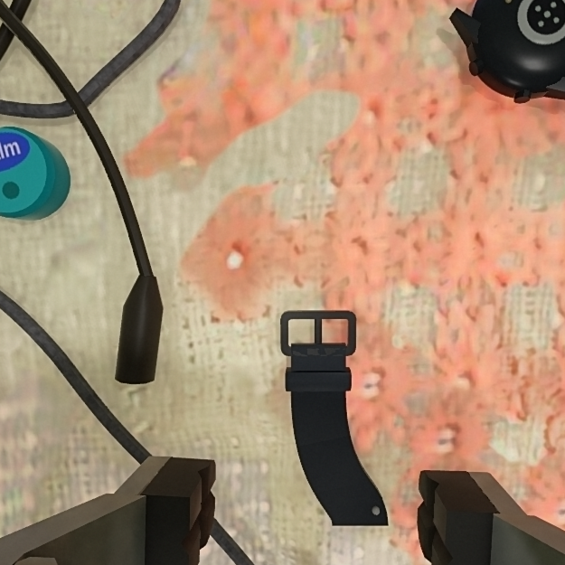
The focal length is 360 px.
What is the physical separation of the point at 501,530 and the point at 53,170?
0.163 metres

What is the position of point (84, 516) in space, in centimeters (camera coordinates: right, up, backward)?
(-3.2, -3.9, -6.1)

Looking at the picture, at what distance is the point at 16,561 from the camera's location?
51mm

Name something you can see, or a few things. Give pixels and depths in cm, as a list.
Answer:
- small teal balm tin (37,181): 13.5 cm

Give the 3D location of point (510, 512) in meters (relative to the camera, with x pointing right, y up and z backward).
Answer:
(0.042, -0.042, -0.062)

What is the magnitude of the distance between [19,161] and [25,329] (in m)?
0.061

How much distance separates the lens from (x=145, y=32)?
0.136 m

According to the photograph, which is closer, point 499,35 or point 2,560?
point 2,560

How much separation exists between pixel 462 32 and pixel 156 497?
165 millimetres

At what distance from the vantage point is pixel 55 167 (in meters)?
0.137

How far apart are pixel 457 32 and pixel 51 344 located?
18.9 centimetres

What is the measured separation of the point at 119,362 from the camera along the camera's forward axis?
134 millimetres

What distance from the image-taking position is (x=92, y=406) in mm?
142

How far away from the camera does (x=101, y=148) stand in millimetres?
137

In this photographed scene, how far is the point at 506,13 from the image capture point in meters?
0.119

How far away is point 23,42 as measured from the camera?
0.133 meters
